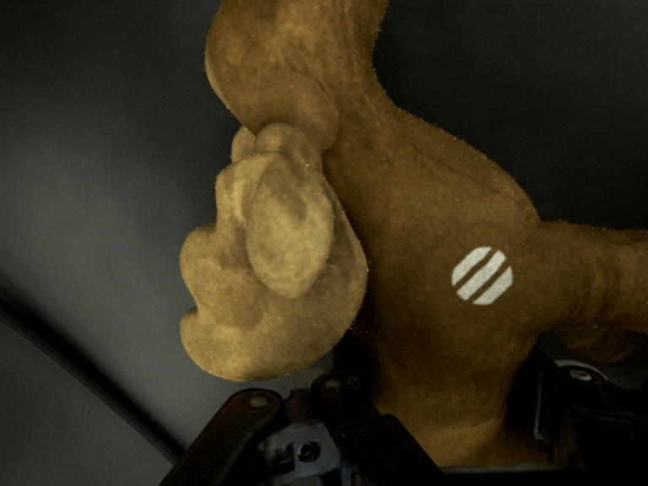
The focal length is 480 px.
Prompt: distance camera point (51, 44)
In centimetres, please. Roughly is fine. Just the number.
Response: 17

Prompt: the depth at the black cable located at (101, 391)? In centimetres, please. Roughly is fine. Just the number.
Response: 21

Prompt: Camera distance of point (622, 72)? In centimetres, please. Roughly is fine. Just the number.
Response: 17

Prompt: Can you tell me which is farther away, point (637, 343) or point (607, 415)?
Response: point (637, 343)

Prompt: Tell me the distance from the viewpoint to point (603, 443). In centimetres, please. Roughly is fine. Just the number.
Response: 9

